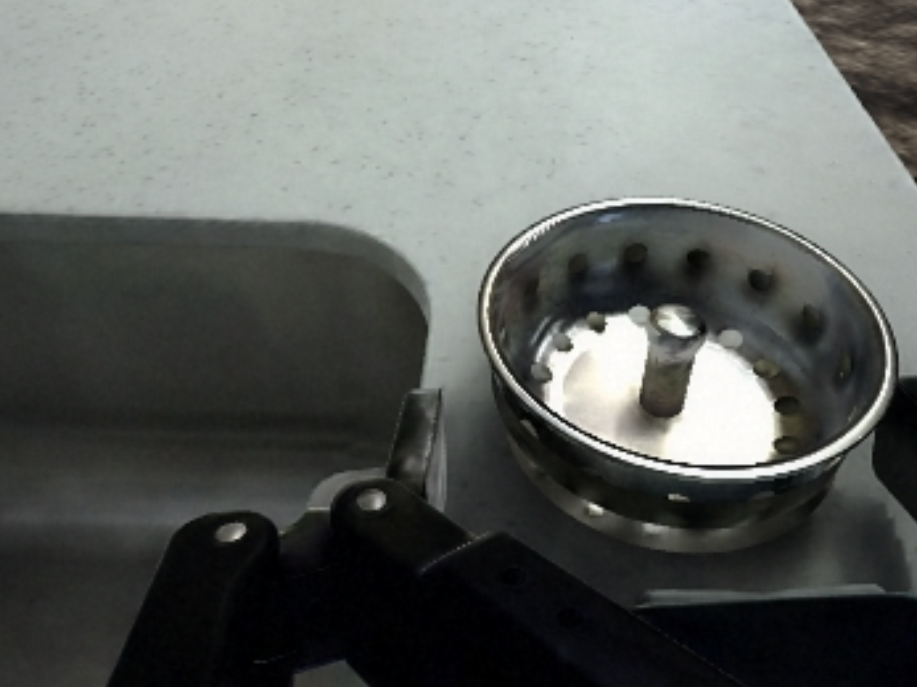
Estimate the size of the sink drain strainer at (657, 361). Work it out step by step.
Physical size: about 7.5 cm
Opposite edges: (484, 275), (845, 455)
Apparent size = sqrt((845 - 484)^2 + (455 - 275)^2) = 403 px
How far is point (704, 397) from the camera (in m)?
0.177
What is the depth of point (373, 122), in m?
0.282
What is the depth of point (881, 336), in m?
0.153
